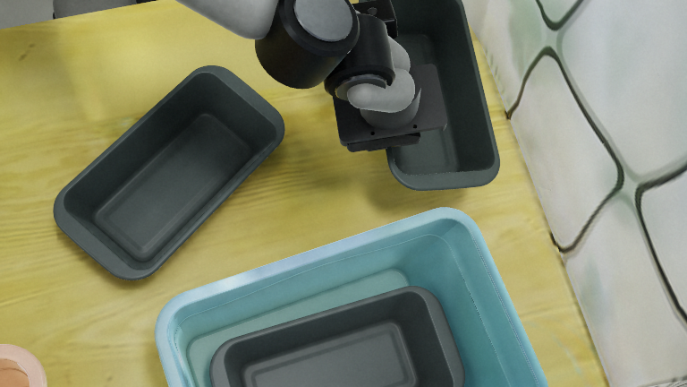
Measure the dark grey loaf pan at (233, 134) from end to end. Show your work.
Physical size ~ 25.5 cm
Opposite edges: (85, 253), (251, 87)
Apparent size = sqrt((251 - 85)**2 + (253 - 87)**2) = 235 px
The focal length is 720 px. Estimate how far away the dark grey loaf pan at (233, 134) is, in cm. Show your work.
Distance from the camera = focal length * physical size / apparent size = 720 * 25.5 / 235 = 78.1 cm
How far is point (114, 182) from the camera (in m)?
0.80
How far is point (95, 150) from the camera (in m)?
0.82
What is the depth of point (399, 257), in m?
0.80
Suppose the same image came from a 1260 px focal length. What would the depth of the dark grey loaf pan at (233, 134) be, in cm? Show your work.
Distance from the camera = focal length * physical size / apparent size = 1260 * 25.5 / 235 = 136.7 cm
